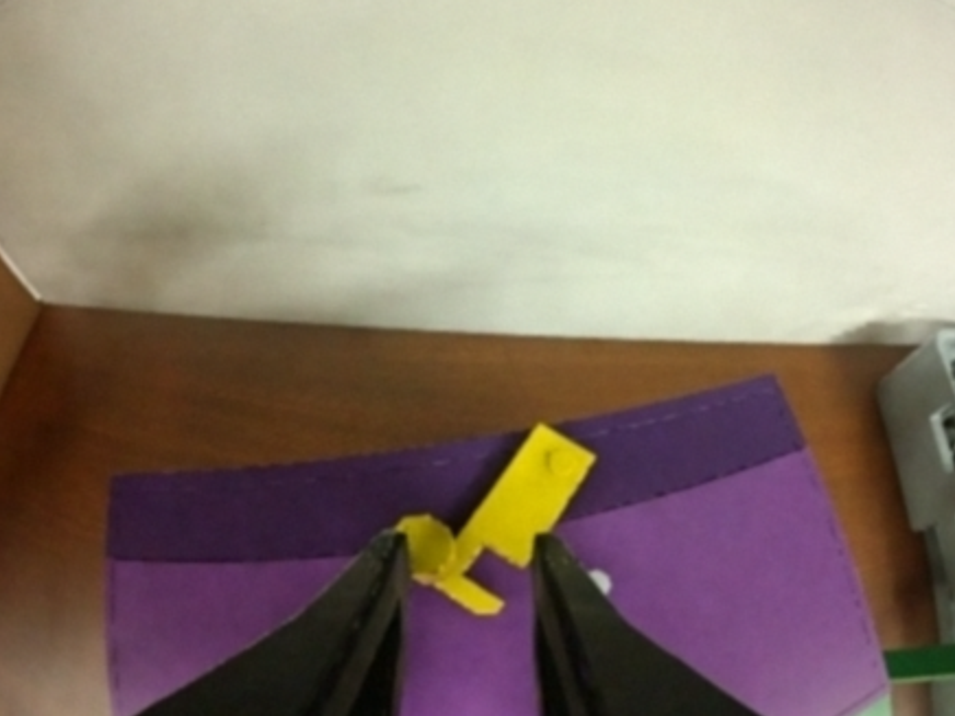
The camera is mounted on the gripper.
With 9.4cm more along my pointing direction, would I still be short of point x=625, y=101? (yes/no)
Yes
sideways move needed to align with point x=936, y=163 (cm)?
Something like 33.3cm right.
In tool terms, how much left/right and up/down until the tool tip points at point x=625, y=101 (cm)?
7.9cm right and 10.5cm up, roughly.
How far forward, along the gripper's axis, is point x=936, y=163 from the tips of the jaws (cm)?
Around 20.8cm to go.
